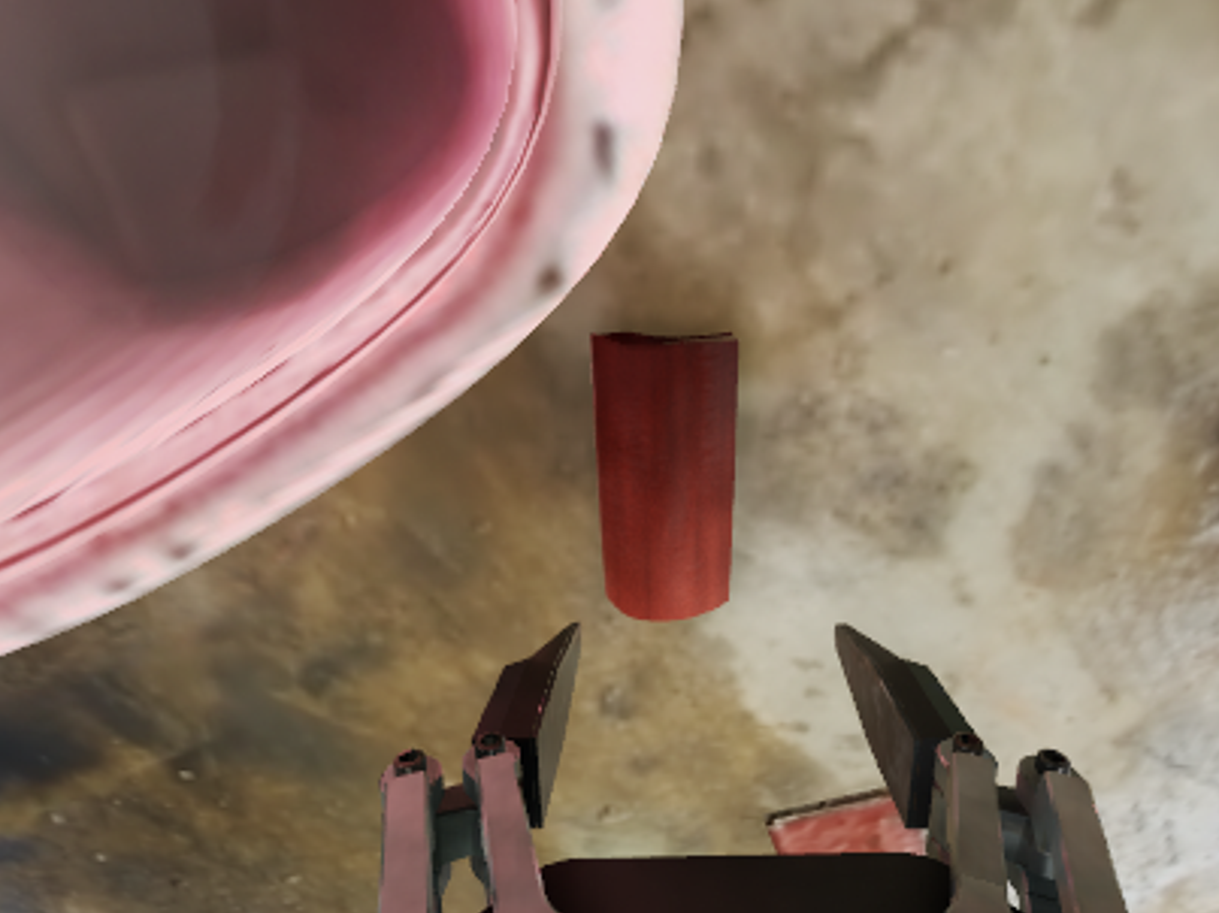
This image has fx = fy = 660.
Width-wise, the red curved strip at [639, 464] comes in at 45 mm.
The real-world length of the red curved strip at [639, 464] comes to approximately 98 mm.
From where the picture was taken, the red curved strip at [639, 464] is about 204 mm away.
